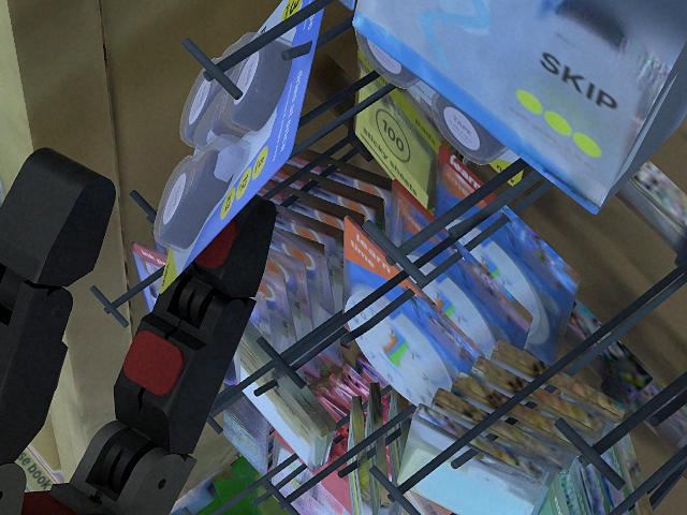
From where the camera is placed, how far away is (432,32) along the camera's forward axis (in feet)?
2.36

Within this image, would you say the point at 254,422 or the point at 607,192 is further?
the point at 254,422

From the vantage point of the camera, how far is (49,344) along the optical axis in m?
0.84

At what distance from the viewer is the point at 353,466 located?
1.18 metres

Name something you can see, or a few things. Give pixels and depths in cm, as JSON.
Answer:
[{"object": "black hook rack", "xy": [624, 371], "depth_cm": 118.7}]

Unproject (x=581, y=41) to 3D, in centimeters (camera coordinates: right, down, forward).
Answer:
(8.5, -7.7, 65.1)

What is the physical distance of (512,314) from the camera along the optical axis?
1.02 m

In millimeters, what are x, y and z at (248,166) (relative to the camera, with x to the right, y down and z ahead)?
(-44, -42, 842)

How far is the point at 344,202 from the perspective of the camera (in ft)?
4.18

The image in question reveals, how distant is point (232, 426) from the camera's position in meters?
1.58

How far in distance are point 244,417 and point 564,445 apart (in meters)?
0.59

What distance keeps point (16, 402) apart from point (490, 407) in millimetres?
274

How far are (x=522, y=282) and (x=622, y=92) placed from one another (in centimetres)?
42.5

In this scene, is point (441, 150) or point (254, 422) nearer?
point (441, 150)

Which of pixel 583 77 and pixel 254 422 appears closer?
pixel 583 77

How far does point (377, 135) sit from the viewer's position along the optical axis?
3.825 feet

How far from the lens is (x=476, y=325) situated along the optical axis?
1.06m

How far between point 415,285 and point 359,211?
270 mm
